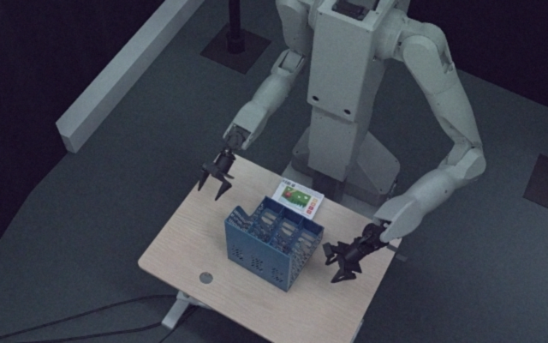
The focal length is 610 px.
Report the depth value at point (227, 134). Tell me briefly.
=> Depth: 214 cm.
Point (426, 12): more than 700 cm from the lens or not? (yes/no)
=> No.
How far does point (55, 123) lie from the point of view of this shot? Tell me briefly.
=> 304 cm.
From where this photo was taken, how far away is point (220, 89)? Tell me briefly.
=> 353 cm or so.
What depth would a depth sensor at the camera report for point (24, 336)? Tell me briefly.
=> The camera is 269 cm from point (24, 336).
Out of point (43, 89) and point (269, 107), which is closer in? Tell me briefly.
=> Point (269, 107) is in front.
